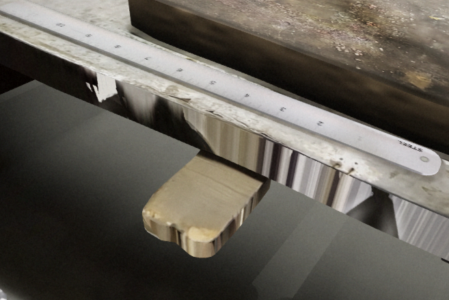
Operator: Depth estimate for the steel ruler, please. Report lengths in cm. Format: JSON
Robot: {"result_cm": 24.9}
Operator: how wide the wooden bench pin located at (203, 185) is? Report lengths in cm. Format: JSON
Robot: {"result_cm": 5.0}
